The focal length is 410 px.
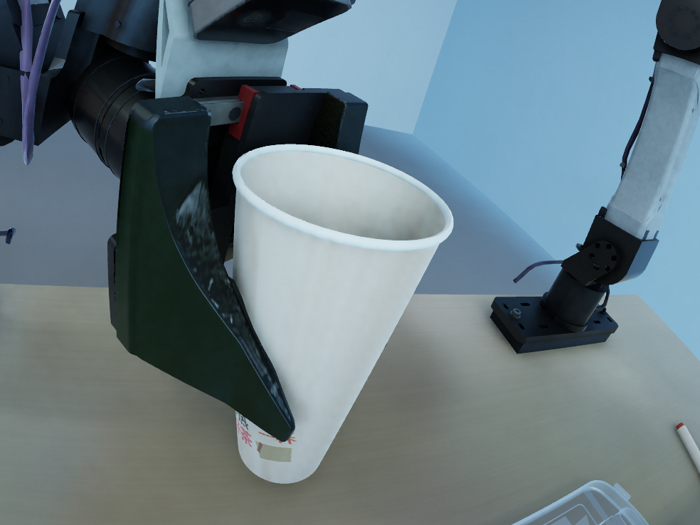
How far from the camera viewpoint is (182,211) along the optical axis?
116 mm

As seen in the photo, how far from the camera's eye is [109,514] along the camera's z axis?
0.19 meters

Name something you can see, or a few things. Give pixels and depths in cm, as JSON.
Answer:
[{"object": "white marker", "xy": [684, 432], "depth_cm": 34.1}, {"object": "white paper cup", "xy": [369, 245], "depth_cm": 10.6}]

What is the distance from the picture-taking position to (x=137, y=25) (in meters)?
0.15

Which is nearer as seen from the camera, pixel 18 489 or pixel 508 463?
pixel 18 489

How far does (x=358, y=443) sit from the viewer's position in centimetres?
28.6

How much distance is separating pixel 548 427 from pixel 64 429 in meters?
0.41

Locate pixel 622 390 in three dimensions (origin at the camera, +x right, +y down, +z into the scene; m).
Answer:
(0.325, 0.154, 0.402)

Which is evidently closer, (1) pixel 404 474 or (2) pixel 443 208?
(2) pixel 443 208

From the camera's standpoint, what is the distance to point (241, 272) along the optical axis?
0.430 ft

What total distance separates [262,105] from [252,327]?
3.16 inches

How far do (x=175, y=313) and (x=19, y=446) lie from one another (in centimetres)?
21.2

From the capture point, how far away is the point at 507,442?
12.31 inches

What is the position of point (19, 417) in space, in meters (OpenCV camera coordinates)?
(-0.242, 0.108, 0.217)

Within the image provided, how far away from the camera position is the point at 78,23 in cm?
14.7

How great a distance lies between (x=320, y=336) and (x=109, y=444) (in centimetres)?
21.1

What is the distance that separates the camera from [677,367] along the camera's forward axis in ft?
1.55

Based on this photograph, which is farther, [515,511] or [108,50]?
[515,511]
